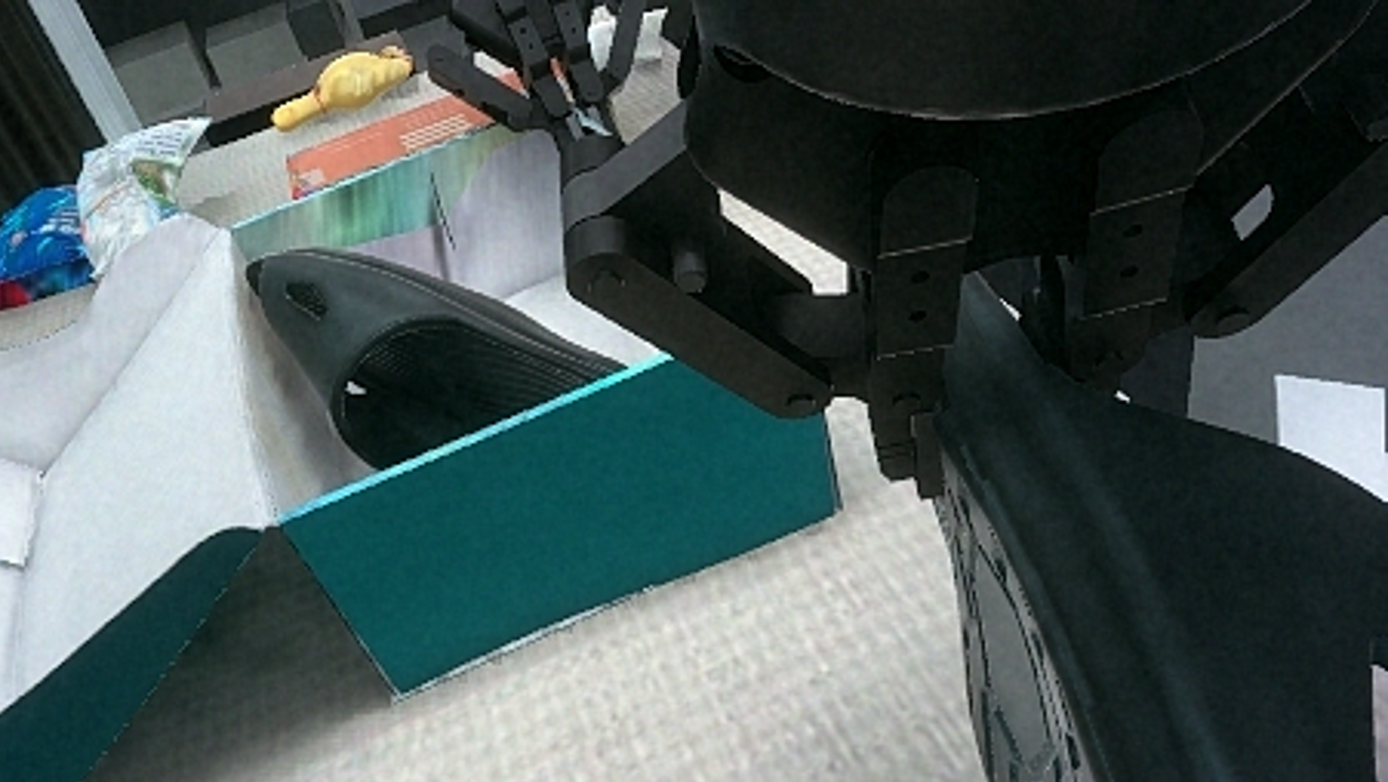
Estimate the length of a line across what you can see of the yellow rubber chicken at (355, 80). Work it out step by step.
Physical size ~ 13.2 cm
Edge pixels: (273, 121), (406, 55)
Size in pixels = sqrt((406 - 273)**2 + (121 - 55)**2) = 148 px
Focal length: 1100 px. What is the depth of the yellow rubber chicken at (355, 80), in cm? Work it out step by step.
Distance = focal length * physical size / size in pixels = 1100 * 13.2 / 148 = 98.1 cm
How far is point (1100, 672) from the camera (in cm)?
13.3
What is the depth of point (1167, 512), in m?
0.15
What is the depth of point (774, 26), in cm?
11.1
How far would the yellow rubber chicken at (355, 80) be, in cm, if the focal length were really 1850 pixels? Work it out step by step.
Distance = focal length * physical size / size in pixels = 1850 * 13.2 / 148 = 165.0 cm
